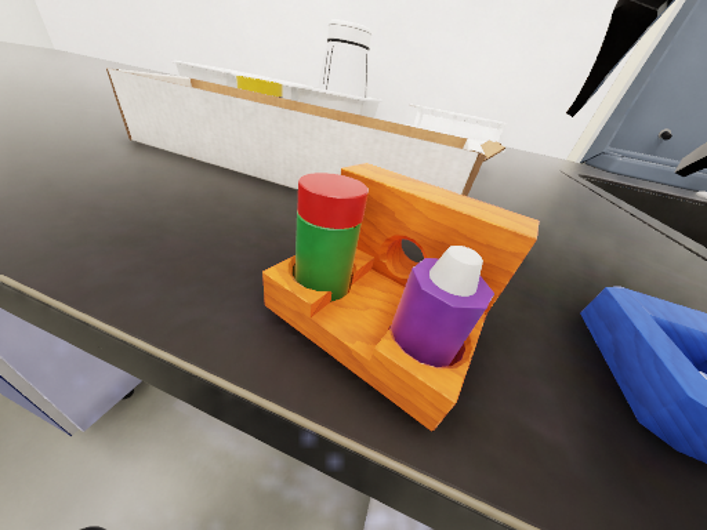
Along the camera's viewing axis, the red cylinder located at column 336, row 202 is six centimetres out.
